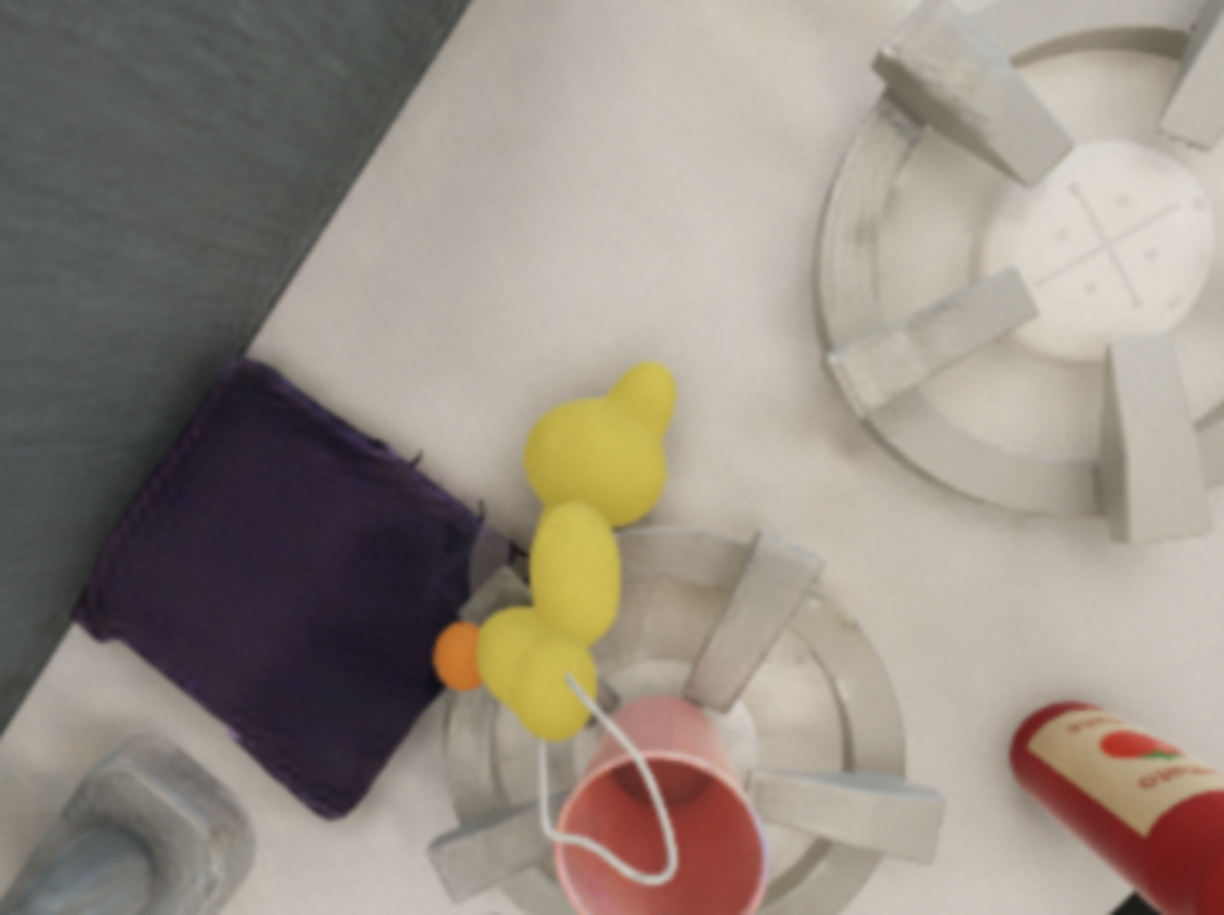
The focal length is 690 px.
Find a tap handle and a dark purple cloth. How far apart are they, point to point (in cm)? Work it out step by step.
Tap handle: at (75, 883), depth ≈ 19.2 cm
Dark purple cloth: at (320, 584), depth ≈ 20.5 cm
Gap in the image plane ≈ 10.4 cm
Depth gap = 20.5 − 19.2 = 1.3 cm
Straight-line distance = √(gap in the image plane² + depth gap²) = √(10.4² + 1.3²) = 10.5 cm
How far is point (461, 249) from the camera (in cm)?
19.8
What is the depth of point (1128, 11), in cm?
16.2
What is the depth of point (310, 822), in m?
0.223
